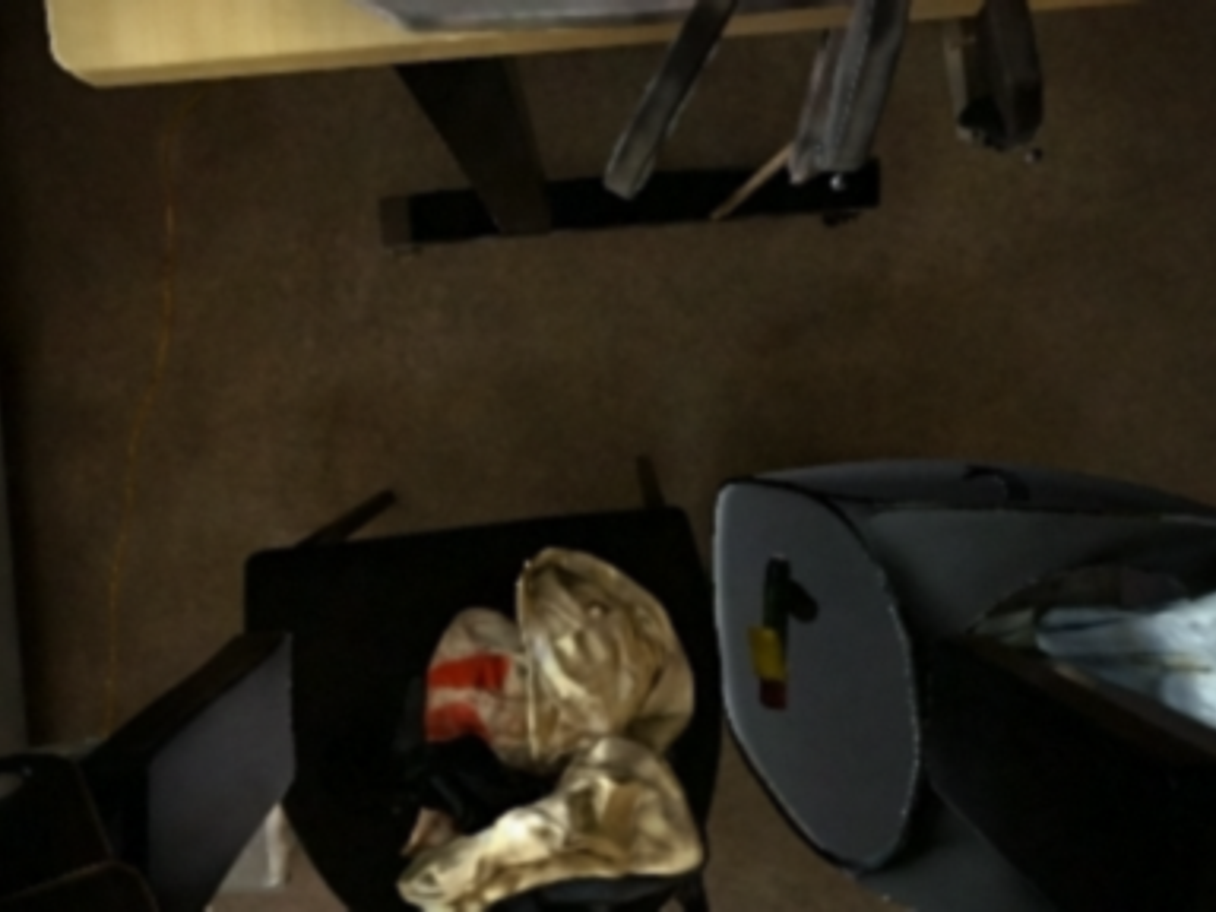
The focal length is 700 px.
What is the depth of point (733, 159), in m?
1.050
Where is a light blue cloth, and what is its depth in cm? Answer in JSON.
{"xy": [1195, 660], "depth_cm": 56.4}
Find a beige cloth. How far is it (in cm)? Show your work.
Pixel: (625, 666)
Opposite edges: (533, 557), (551, 879)
Apparent size = sqrt((551 - 533)^2 + (879 - 557)^2) = 323 px
True size: about 25.2 cm
Depth = focal length * true size / apparent size = 700 * 25.2 / 323 = 54.6 cm
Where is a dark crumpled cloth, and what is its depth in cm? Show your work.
Pixel: (460, 764)
Opposite edges: (449, 816), (493, 748)
Apparent size = sqrt((493 - 449)^2 + (816 - 748)^2) = 81 px
True size: about 6.2 cm
Depth = focal length * true size / apparent size = 700 * 6.2 / 81 = 53.6 cm
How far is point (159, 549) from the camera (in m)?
1.200
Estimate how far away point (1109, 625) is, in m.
0.607
